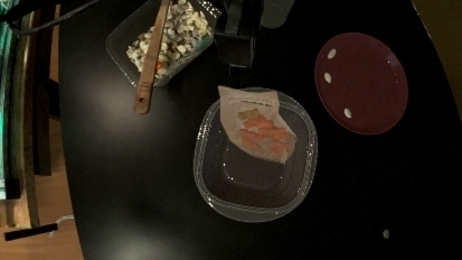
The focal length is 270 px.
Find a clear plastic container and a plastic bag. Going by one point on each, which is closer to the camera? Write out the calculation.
Clear plastic container: pixel (214, 169), depth ≈ 40.2 cm
Plastic bag: pixel (253, 117), depth ≈ 34.9 cm
Depths: 34.9 < 40.2
Closer: plastic bag
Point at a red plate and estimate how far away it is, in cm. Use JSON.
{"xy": [375, 101], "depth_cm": 40.5}
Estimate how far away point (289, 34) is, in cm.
45.4
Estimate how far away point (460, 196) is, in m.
0.35
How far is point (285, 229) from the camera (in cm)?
39.4
